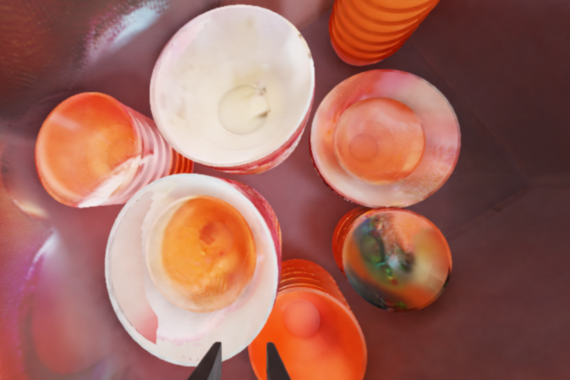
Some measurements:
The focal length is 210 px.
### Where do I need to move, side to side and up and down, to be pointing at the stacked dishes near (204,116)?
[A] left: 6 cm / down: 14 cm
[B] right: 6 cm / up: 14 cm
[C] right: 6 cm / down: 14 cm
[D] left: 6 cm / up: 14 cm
[D]

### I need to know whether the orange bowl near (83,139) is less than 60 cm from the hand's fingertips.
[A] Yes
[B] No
[A]

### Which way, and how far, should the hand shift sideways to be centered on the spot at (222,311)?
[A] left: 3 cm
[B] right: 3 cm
[A]

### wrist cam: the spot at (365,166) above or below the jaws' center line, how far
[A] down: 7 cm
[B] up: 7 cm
[B]

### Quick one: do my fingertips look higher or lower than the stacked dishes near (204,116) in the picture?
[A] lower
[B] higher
[A]

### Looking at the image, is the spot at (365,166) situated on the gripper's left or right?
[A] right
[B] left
[A]

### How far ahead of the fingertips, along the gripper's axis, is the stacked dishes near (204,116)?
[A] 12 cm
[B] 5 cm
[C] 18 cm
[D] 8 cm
[C]

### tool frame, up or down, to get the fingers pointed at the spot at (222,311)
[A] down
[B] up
[A]

